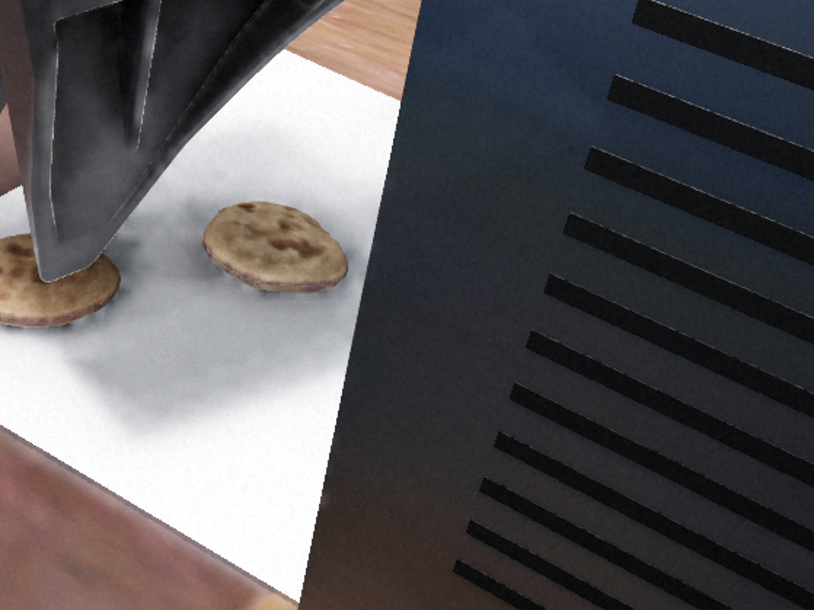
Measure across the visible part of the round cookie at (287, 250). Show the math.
Physical span ≈ 4.0 cm
Endpoints: (203, 232), (347, 263)
Apparent span = √((347 − 203)² + (263 − 232)²) = 147 px
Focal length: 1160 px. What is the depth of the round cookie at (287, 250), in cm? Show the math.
Depth = focal length × physical span / apparent span = 1160 × 4.0 / 147 = 31.6 cm
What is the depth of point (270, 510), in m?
0.250
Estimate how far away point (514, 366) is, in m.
0.155
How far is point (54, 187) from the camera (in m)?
0.239
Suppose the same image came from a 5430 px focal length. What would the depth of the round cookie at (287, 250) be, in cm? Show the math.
Depth = focal length × physical span / apparent span = 5430 × 4.0 / 147 = 147.8 cm
